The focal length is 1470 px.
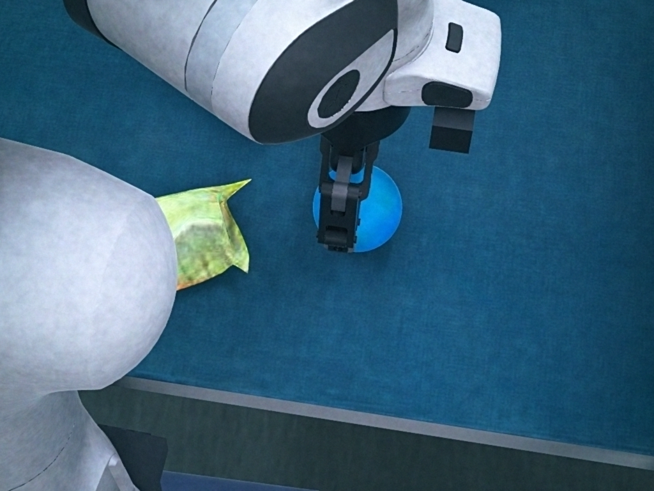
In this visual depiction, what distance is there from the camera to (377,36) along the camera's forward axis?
783 mm

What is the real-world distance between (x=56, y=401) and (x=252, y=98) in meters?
0.197

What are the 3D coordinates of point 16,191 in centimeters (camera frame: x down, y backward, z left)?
(-2.4, -64.5, 13.6)

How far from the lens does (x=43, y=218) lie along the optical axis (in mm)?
640

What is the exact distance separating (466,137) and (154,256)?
0.306 m

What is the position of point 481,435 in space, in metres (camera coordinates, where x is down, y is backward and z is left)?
(0.134, -1.038, -0.109)

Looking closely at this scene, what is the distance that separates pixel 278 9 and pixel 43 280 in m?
0.209

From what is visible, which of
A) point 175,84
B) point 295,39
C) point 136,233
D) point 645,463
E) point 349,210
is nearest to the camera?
point 136,233

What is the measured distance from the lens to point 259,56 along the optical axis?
0.758 m

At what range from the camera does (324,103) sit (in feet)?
2.583

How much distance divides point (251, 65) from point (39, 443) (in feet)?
0.788

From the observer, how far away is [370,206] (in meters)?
1.052

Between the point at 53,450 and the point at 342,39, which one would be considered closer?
the point at 342,39

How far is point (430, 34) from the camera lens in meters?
0.891

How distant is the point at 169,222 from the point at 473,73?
0.281 meters

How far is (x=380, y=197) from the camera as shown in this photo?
105.5cm

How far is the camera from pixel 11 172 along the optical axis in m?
0.653

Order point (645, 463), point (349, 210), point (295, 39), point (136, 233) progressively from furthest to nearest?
point (645, 463) > point (349, 210) > point (295, 39) > point (136, 233)

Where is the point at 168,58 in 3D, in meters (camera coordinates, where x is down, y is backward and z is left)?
(-0.100, -0.789, 0.085)

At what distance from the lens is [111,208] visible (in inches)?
25.67

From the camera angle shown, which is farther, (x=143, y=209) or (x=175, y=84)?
(x=175, y=84)

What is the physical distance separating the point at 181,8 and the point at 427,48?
0.178m
